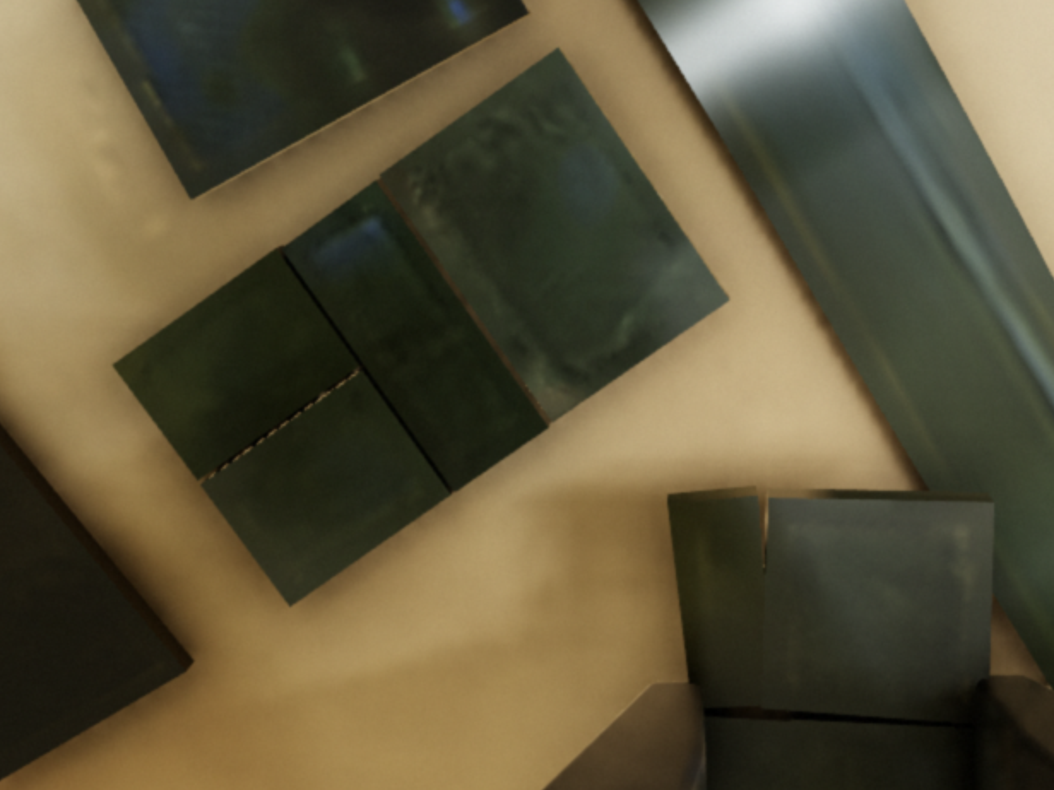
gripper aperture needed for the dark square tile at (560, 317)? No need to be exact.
2 centimetres
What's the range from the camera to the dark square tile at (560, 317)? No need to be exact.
12 centimetres
